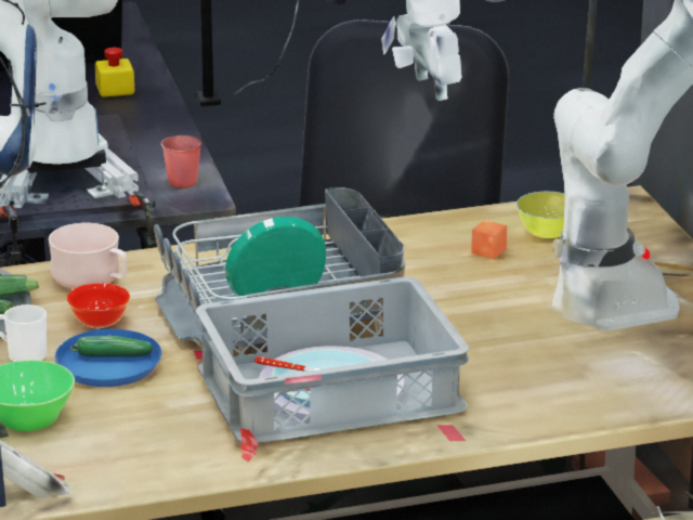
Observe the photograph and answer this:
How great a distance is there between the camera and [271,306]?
425.6 centimetres

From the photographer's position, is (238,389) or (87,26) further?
(87,26)

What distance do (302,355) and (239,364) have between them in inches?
4.32

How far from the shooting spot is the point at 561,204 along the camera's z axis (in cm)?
479.9

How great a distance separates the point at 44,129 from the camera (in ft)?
15.640

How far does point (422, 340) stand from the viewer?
168.28 inches

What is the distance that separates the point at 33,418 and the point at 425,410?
2.109ft

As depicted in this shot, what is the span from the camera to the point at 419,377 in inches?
160.87

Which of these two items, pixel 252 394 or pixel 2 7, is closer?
pixel 252 394

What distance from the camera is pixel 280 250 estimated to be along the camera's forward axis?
4327 millimetres

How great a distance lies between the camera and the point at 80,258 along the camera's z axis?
14.729ft

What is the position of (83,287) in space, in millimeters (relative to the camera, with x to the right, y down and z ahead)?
(-468, 49, 4446)

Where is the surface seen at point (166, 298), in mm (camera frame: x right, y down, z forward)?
(-323, 69, 4471)

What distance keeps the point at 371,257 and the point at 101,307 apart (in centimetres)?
50.0

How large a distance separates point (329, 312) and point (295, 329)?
67 millimetres

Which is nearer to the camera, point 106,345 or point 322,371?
point 322,371

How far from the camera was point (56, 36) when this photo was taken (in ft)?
15.486
